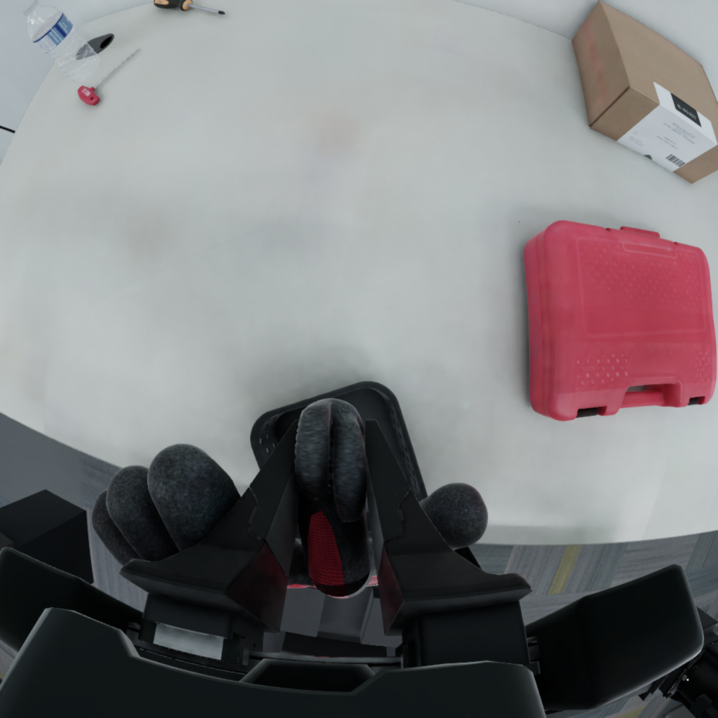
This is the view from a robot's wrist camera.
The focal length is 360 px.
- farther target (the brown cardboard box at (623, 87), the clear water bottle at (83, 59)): clear water bottle
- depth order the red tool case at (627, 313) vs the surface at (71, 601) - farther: red tool case at (627, 313)
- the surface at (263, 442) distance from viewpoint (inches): 13.0
